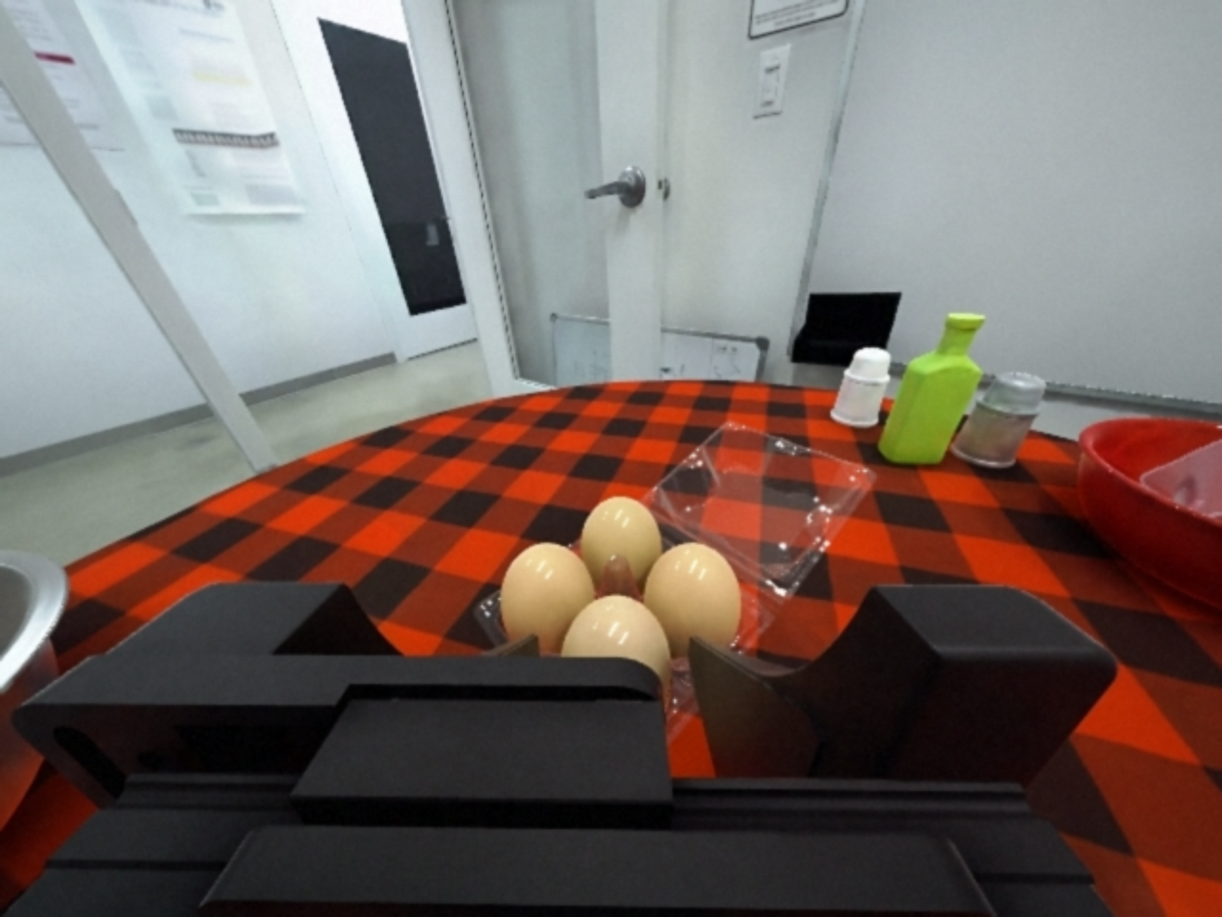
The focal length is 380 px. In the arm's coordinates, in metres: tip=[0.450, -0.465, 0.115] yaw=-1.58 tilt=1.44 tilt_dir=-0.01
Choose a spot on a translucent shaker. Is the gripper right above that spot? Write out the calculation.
Translucent shaker: pixel (988, 425)
Spot straight below the gripper: (617, 702)
Error right in the image ~ 0.302 m
Error up in the image ~ 0.190 m
Image right, in the arm's axes = (cos(yaw), sin(yaw)) = (cos(-1.58), sin(-1.58)) = (-0.009, -1.000)
Image up, in the arm's axes = (-sin(yaw), cos(yaw)) = (1.000, -0.009)
Move = error right * image right + error up * image up = 0.302 * (-0.009, -1.000) + 0.190 * (1.000, -0.009) = (0.187, -0.304) m
New position = tip + move = (0.450, -0.465) + (0.187, -0.304) = (0.637, -0.769) m
Distance to move = sqrt(0.187**2 + (-0.304)**2) = 0.357 m
Lined up (within 0.02 m)? 0.357 >= 0.02, so no
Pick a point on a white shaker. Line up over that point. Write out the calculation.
White shaker: pixel (863, 411)
Spot straight below the gripper: (617, 702)
Error right in the image ~ 0.247 m
Error up in the image ~ 0.258 m
Image right, in the arm's axes = (cos(yaw), sin(yaw)) = (cos(-1.58), sin(-1.58)) = (-0.009, -1.000)
Image up, in the arm's axes = (-sin(yaw), cos(yaw)) = (1.000, -0.009)
Move = error right * image right + error up * image up = 0.247 * (-0.009, -1.000) + 0.258 * (1.000, -0.009) = (0.256, -0.249) m
New position = tip + move = (0.450, -0.465) + (0.256, -0.249) = (0.706, -0.714) m
Distance to move = sqrt(0.256**2 + (-0.249)**2) = 0.357 m
Lined up to begin with (within 0.02 m)? 0.357 >= 0.02, so no
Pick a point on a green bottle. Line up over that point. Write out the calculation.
Green bottle: pixel (944, 404)
Spot straight below the gripper: (617, 702)
Error right in the image ~ 0.257 m
Error up in the image ~ 0.187 m
Image right, in the arm's axes = (cos(yaw), sin(yaw)) = (cos(-1.58), sin(-1.58)) = (-0.009, -1.000)
Image up, in the arm's axes = (-sin(yaw), cos(yaw)) = (1.000, -0.009)
Move = error right * image right + error up * image up = 0.257 * (-0.009, -1.000) + 0.187 * (1.000, -0.009) = (0.185, -0.259) m
New position = tip + move = (0.450, -0.465) + (0.185, -0.259) = (0.635, -0.724) m
Distance to move = sqrt(0.185**2 + (-0.259)**2) = 0.318 m
Lined up to begin with (within 0.02 m)? 0.318 >= 0.02, so no
